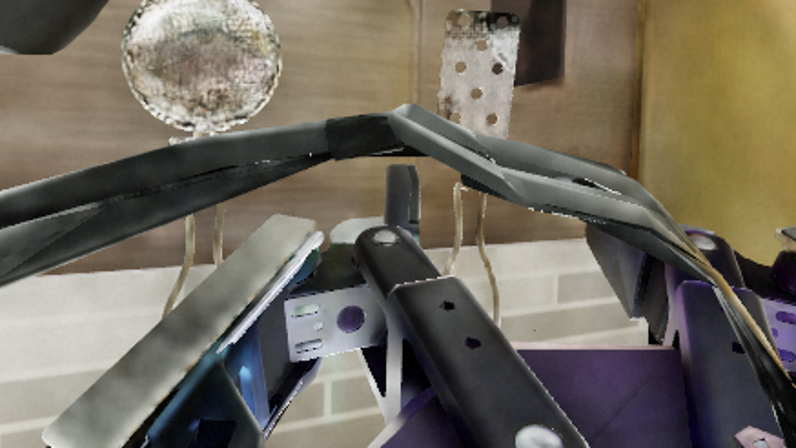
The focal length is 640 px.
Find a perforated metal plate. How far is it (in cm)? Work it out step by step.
Location: (474, 73)
Edge pixels: (441, 68), (513, 76)
Size in the image = sqrt((513 - 441)^2 + (76 - 68)^2) = 72 px
True size ≈ 2.7 cm
Distance = focal length * true size / size in the image = 640 * 2.7 / 72 = 24.0 cm
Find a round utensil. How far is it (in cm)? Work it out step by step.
Location: (219, 33)
Edge pixels: (144, 0), (257, 112)
Size in the image = sqrt((257 - 144)^2 + (112 - 0)^2) = 159 px
True size ≈ 4.4 cm
Distance = focal length * true size / size in the image = 640 * 4.4 / 159 = 17.7 cm
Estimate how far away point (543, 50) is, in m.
0.315
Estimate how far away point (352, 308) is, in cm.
12.0
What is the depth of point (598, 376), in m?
0.093
